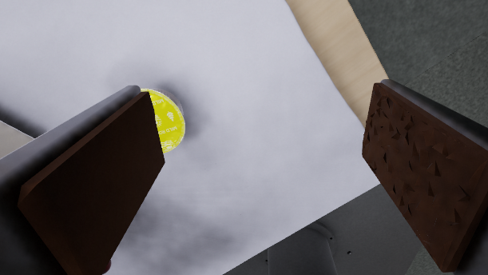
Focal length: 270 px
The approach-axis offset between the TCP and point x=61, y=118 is 14.6 centimeters.
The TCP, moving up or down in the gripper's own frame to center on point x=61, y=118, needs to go 5.3 centimeters down.
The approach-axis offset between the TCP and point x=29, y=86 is 14.7 centimeters.
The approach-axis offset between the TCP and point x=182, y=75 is 14.6 centimeters.
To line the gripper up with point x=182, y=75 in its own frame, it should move 6.3 centimeters to the left and 1.8 centimeters down.
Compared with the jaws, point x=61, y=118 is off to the left.
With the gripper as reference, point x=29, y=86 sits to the left.
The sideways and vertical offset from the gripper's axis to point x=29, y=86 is 18.6 centimeters to the left and 2.5 centimeters down.
